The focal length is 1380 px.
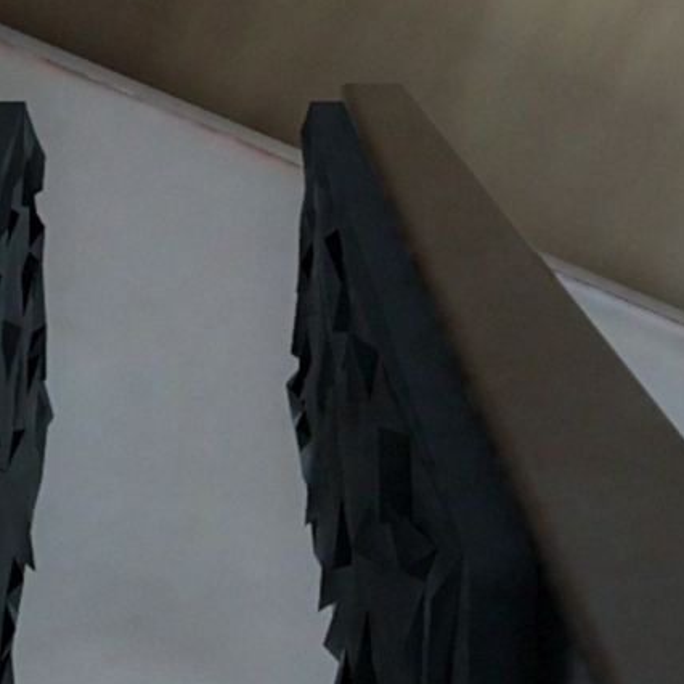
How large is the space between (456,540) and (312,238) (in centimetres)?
4.3

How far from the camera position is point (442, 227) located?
2.45 inches

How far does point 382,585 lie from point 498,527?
0.49 inches

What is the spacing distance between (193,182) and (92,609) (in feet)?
0.15

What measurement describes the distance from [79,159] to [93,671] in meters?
0.05

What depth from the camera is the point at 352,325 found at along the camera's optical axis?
0.199 ft

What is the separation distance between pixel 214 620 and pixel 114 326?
0.03 meters

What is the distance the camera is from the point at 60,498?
0.448 ft

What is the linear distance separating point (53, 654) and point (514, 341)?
10.2 centimetres

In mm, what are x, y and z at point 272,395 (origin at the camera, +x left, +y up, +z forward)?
(7, -5, 137)

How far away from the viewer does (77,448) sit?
0.444ft

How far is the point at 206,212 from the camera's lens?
13.1cm

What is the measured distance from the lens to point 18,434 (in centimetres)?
7.1

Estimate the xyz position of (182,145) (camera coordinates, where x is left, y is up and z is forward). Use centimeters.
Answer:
(1.5, 1.8, 12.9)

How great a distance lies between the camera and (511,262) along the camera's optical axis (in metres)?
0.06

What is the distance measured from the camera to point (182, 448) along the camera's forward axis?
5.41 inches

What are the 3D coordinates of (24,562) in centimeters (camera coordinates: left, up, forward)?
(1.7, -1.2, 7.2)

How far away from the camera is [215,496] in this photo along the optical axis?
0.457 feet
